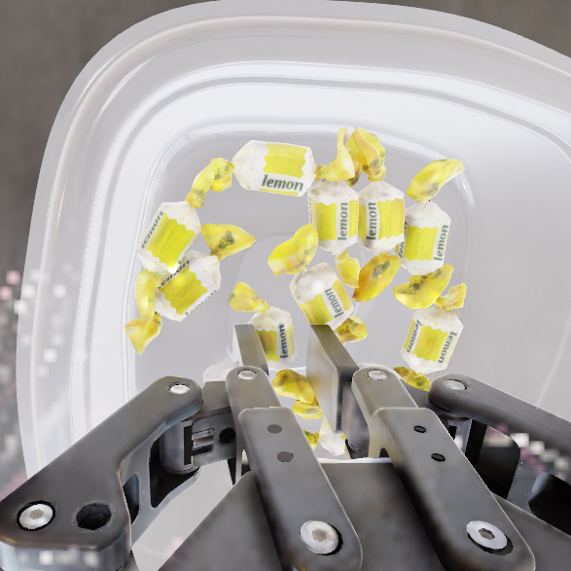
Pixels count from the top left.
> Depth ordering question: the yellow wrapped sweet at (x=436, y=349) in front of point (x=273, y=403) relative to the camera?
No.
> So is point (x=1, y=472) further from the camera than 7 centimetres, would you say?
Yes.
